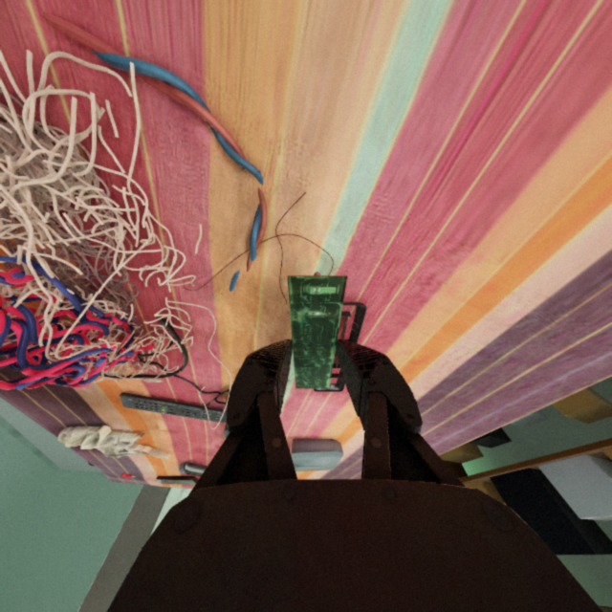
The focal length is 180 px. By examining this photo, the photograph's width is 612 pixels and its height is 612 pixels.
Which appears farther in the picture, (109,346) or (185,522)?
(109,346)

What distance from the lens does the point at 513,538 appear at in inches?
1.41

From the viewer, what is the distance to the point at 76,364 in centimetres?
15.3

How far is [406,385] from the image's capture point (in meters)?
0.10

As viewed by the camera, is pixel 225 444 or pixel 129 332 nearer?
pixel 225 444

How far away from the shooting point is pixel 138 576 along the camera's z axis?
3.2 cm

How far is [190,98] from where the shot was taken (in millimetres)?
105

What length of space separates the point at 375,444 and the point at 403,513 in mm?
29

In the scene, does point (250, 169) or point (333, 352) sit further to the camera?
point (333, 352)

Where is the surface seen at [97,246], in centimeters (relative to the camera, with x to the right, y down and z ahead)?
(-17.4, -5.0, 15.1)

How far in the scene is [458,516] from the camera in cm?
3.9

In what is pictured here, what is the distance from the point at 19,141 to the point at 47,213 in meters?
0.05

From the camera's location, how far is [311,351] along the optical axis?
0.563 feet

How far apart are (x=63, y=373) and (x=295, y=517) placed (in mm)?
233

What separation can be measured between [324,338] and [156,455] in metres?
0.62

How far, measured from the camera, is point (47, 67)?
91 mm

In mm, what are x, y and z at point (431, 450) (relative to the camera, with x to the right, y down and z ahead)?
(48, 56, 69)
